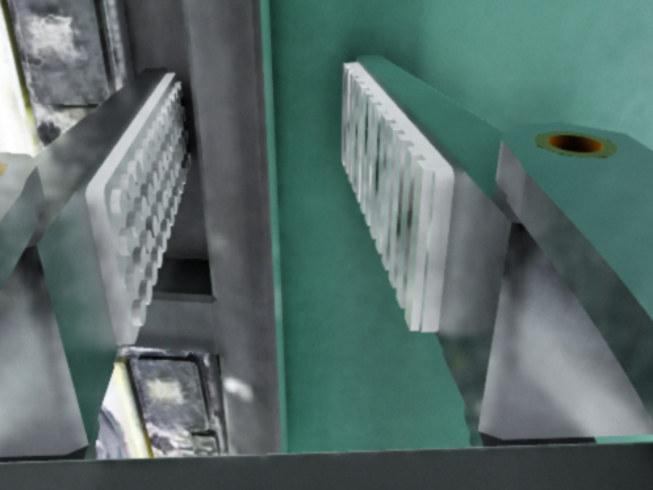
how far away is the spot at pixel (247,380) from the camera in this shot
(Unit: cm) 11.9 cm or so.
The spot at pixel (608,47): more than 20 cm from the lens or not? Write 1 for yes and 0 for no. 0
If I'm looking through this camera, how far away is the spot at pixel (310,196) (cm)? Close to 12.0 cm.
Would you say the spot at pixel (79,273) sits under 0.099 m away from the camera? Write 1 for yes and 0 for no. 1
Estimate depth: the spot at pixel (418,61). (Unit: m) It's roughly 0.102 m from the lens.
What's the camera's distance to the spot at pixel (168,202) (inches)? 3.3 in or so.
